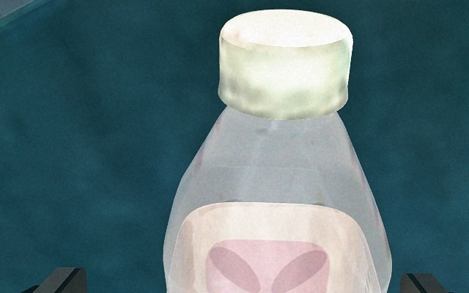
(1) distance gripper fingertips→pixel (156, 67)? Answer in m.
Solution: 0.072
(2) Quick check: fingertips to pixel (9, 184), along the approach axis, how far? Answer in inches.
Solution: 1.3
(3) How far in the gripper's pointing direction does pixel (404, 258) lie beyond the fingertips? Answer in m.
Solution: 0.043
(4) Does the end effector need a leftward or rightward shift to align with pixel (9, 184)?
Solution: left
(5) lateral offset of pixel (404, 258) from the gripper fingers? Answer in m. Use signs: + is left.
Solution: -0.058
